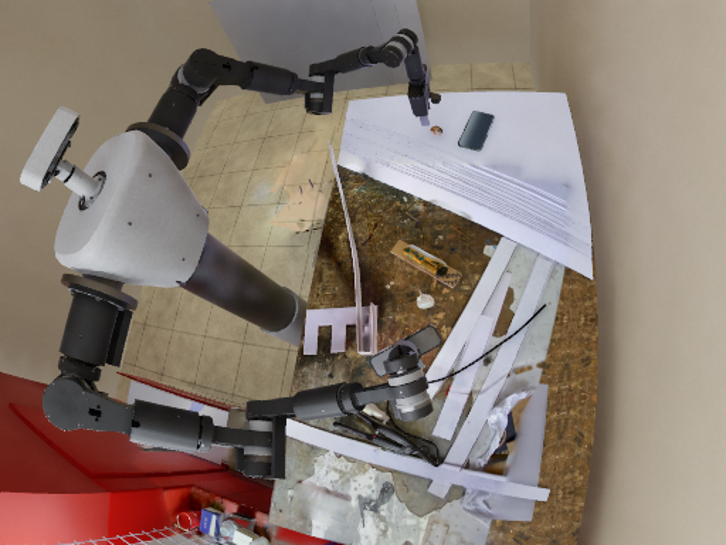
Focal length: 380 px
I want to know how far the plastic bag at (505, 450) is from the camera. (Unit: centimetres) Approximately 78.9 cm.
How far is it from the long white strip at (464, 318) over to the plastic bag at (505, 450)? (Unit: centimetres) It's about 35.4 cm.
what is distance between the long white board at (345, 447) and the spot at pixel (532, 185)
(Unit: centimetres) 89.5 cm or so.
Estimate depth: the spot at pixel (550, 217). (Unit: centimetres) 96.0 cm or so.
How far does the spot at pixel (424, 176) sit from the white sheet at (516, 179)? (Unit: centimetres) approx 28.6 cm
